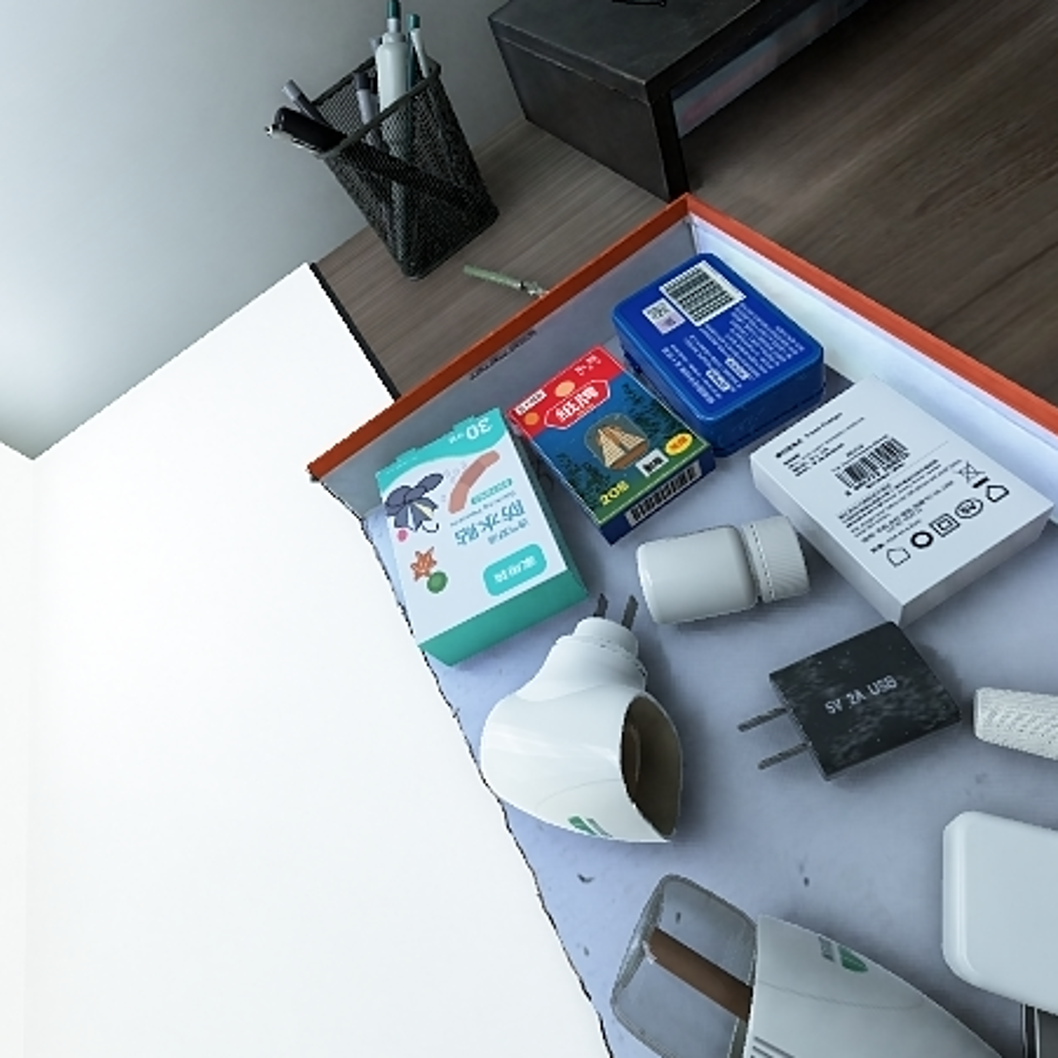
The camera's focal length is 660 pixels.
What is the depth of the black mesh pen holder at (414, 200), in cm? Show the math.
Real size: about 7.8 cm
Edges: (352, 201), (457, 122)
Size in the image = sqrt((457 - 352)^2 + (201 - 122)^2) = 131 px
Distance from the camera = focal length * real size / size in the image = 660 * 7.8 / 131 = 39.3 cm
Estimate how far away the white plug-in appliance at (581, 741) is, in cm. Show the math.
Real size: about 6.8 cm
Edges: (581, 619), (581, 832)
Size in the image = 832 - 619 = 213 px
Distance from the camera = focal length * real size / size in the image = 660 * 6.8 / 213 = 21.1 cm
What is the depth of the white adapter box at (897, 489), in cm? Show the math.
Real size: about 7.5 cm
Edges: (819, 410), (982, 574)
Size in the image = sqrt((982 - 819)^2 + (574 - 410)^2) = 231 px
Distance from the camera = focal length * real size / size in the image = 660 * 7.5 / 231 = 21.4 cm
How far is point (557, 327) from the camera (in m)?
0.317
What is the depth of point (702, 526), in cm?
26.4
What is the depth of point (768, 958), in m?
0.151
